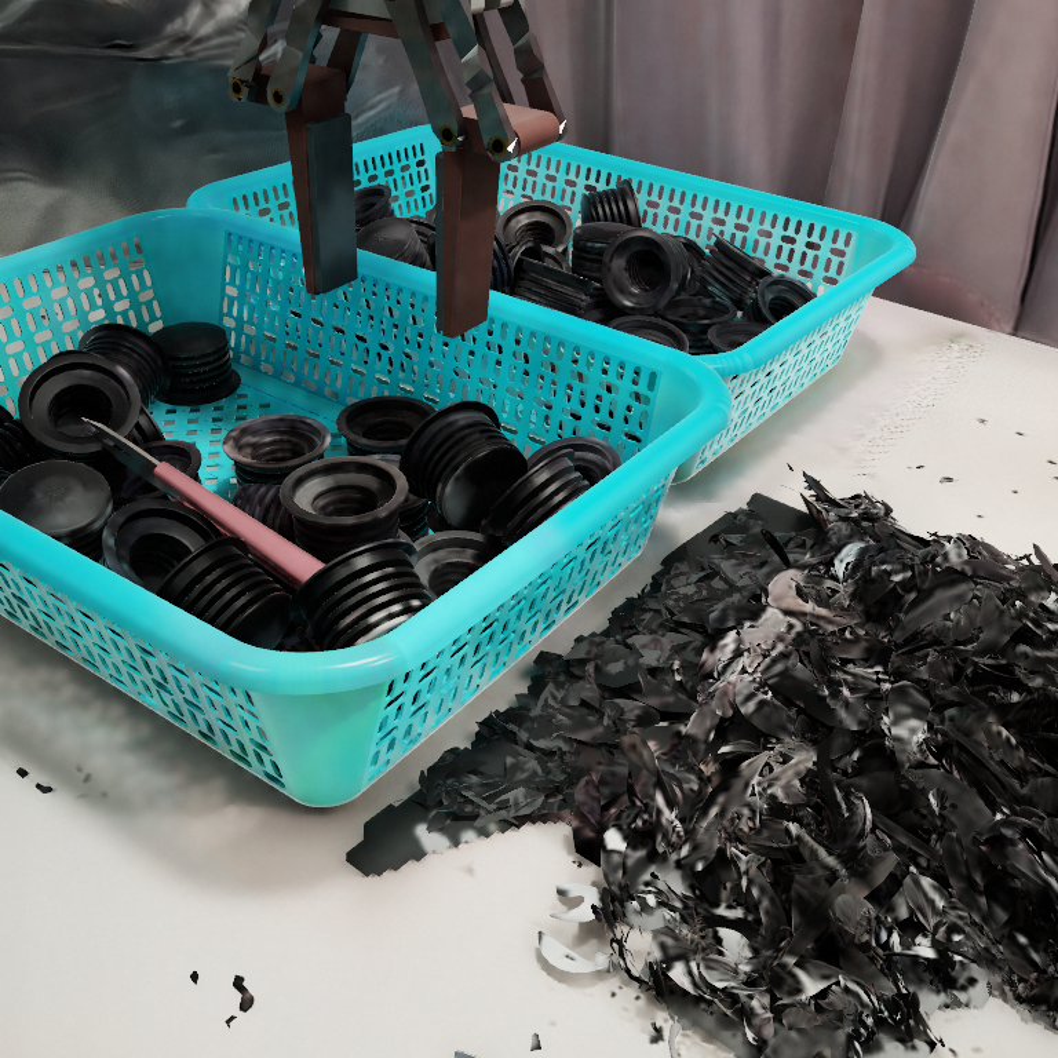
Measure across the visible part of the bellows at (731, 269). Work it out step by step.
Actual size ~ 2.4 cm
Opposite edges: (714, 295), (744, 252)
Apparent size = sqrt((744 - 714)**2 + (295 - 252)**2) = 52 px
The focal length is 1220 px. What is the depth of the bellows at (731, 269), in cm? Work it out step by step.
Depth = focal length * actual size / apparent size = 1220 * 2.4 / 52 = 56.3 cm
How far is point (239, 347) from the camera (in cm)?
53.0
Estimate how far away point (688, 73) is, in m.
0.68
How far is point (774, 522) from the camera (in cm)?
45.4
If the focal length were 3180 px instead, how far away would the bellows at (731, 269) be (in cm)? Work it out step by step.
Depth = focal length * actual size / apparent size = 3180 * 2.4 / 52 = 146.8 cm
